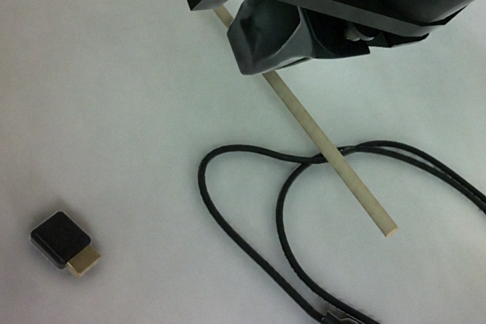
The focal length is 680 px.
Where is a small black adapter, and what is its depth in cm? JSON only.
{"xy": [63, 235], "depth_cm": 27.7}
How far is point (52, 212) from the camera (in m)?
0.292
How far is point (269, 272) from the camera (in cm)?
30.3
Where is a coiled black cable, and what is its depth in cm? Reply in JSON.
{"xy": [202, 181], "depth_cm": 32.1}
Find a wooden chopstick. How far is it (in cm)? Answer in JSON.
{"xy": [280, 87], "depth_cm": 27.1}
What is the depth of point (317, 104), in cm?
38.5
